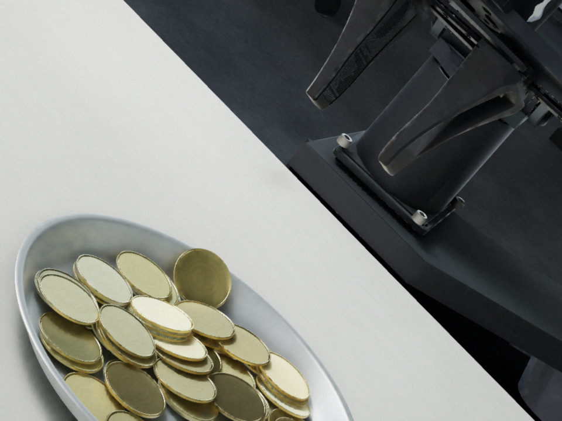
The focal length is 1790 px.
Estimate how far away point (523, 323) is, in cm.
115.8
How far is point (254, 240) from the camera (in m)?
1.040
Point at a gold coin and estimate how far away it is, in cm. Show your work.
Pixel: (127, 335)
Edges: (101, 306), (151, 356)
Span in pixels = √((151 − 101)² + (356 − 306)²) = 71 px
Actual span ≈ 3.3 cm
Depth = focal length × actual span ÷ span in pixels = 1790 × 3.3 ÷ 71 = 83.2 cm
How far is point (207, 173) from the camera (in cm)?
106.5
